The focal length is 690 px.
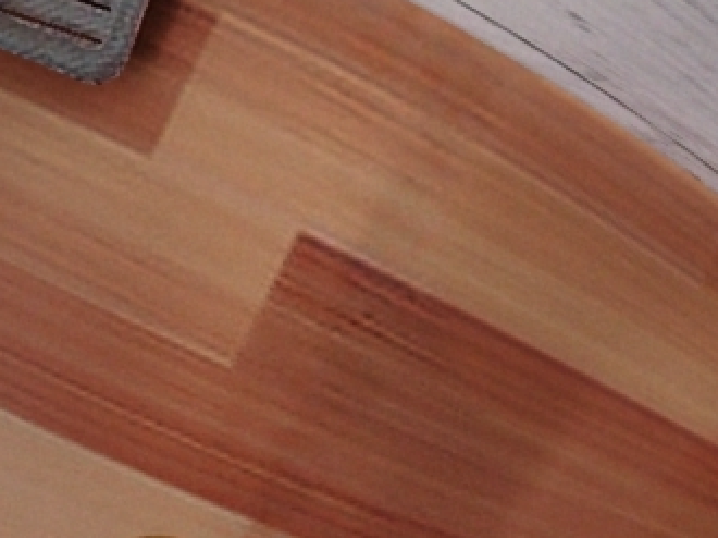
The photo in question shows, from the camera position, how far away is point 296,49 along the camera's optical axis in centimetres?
12.1

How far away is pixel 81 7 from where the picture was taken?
0.332ft

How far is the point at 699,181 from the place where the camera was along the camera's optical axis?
0.141 metres

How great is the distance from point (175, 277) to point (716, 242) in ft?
0.387

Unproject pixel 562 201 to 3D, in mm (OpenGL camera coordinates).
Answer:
(41, 13, -136)

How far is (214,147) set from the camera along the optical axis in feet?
0.400

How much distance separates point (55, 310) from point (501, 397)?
92mm

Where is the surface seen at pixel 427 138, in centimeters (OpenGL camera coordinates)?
(1.3, 2.4, -12.8)

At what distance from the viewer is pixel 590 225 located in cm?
13.8

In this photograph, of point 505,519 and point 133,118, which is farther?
point 505,519

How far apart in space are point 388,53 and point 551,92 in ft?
0.110

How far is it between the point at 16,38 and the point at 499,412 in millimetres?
118

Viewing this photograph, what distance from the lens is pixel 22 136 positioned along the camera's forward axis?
0.115 m

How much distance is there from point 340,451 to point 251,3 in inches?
3.51

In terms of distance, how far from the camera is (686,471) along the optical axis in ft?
0.515

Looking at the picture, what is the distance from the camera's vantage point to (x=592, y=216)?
138mm

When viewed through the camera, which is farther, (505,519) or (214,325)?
(505,519)

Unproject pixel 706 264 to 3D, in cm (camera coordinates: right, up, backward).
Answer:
(7.9, 0.1, -14.5)

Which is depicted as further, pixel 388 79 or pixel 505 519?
pixel 505 519

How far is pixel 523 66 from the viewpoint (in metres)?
0.129
